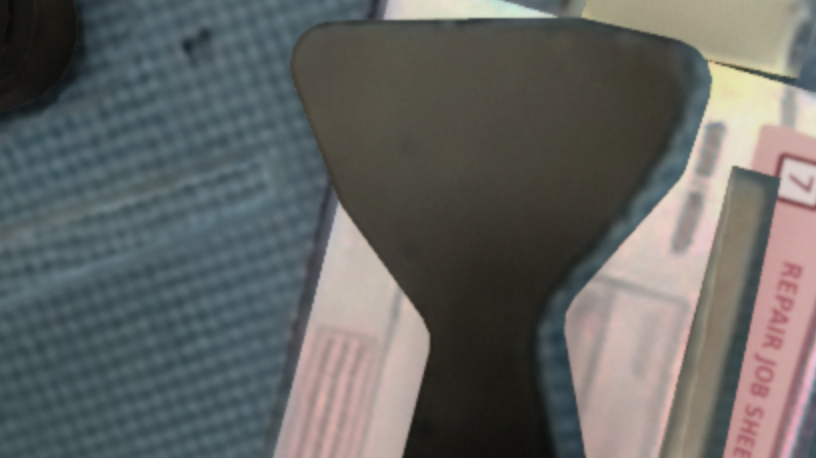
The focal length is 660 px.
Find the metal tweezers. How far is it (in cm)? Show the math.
Location: (685, 445)
Endpoints: (683, 358), (739, 372)
Apparent size = sqrt((739 - 683)^2 + (372 - 358)^2) = 58 px
Physical size: about 1.0 cm
Distance = focal length * physical size / apparent size = 660 * 1.0 / 58 = 11.4 cm
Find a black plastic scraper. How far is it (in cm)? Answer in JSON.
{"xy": [533, 131], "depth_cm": 9.0}
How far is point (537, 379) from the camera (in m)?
0.095
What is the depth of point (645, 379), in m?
0.129
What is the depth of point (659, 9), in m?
0.120
